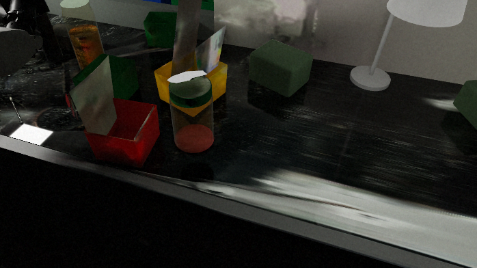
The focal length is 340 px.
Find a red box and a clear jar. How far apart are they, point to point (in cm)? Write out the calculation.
Red box: pixel (130, 131), depth ≈ 81.6 cm
Clear jar: pixel (195, 128), depth ≈ 71.3 cm
Difference across the image ≈ 16.4 cm
Depth difference = 81.6 − 71.3 = 10.3 cm
Straight-line distance = √(difference across the image² + depth difference²) = √(16.4² + 10.3²) = 19.4 cm
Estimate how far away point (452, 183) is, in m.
0.71
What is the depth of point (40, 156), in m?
0.77
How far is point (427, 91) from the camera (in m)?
0.94
